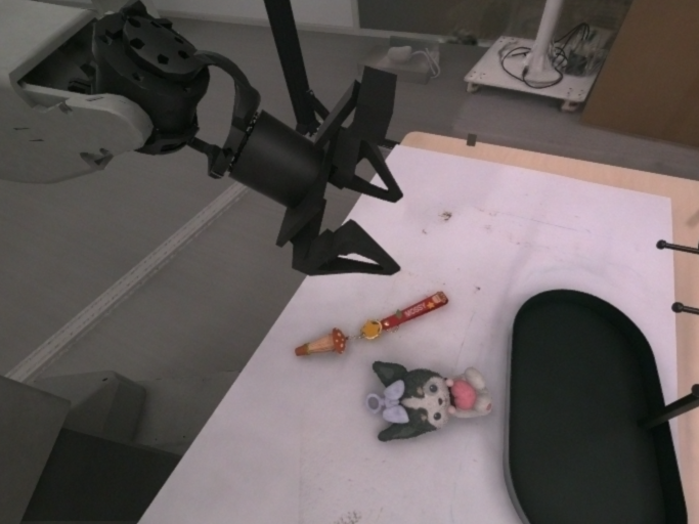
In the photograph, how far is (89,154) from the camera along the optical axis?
0.778ft

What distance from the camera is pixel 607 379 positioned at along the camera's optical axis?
1.273 feet

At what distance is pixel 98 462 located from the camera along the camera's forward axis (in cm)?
52.7

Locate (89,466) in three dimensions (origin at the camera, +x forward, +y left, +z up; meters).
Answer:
(0.511, 0.380, -0.300)

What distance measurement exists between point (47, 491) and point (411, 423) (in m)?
0.48

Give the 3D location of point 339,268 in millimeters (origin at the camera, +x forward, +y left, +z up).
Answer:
(285, 8, -5)

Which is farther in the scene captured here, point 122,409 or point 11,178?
point 122,409

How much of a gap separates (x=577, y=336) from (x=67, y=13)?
1.904 ft

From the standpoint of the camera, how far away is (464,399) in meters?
0.35

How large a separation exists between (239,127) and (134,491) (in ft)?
2.18

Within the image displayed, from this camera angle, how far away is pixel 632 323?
39.7cm

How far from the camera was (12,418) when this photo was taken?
40.5 cm

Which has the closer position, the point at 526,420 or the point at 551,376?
the point at 526,420

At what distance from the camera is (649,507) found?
0.31m

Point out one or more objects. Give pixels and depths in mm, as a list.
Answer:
- red strap keychain (435,301): 469 mm
- black hook stand (584,392): 383 mm

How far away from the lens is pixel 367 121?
206mm

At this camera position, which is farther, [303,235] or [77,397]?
[77,397]

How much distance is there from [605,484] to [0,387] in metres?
0.66
